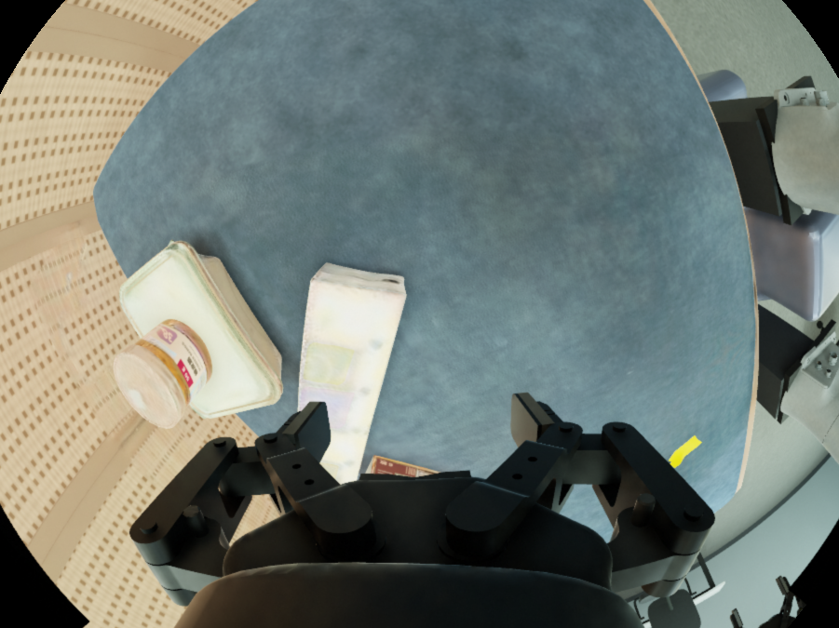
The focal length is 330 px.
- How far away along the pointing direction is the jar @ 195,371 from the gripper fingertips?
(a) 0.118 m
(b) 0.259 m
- (a)
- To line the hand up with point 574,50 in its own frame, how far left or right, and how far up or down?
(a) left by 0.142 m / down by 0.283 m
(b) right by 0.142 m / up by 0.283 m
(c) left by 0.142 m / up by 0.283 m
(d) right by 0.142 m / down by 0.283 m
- (b)
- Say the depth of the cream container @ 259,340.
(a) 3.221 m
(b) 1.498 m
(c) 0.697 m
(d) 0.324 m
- (d)
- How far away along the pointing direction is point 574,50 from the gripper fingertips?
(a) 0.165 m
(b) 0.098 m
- (b)
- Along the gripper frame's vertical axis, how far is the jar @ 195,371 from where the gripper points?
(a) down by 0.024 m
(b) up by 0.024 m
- (a)
